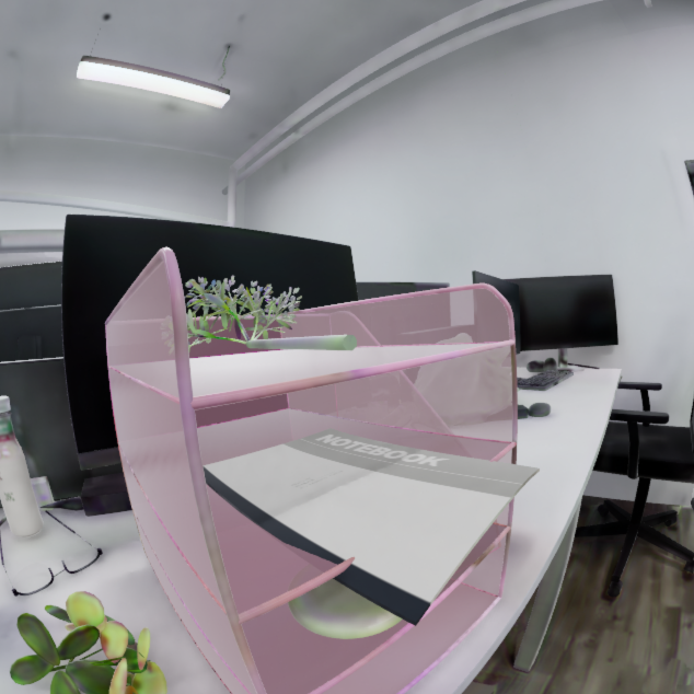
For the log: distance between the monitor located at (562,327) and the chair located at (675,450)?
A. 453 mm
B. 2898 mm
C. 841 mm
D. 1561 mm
C

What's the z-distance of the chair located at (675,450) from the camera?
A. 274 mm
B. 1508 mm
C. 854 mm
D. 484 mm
C

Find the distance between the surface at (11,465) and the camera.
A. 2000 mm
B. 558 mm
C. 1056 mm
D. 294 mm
D

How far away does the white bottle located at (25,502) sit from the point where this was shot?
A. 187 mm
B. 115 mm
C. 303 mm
C

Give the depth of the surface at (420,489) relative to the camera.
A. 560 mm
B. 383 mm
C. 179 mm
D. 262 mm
C

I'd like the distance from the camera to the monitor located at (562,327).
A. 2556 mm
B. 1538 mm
B

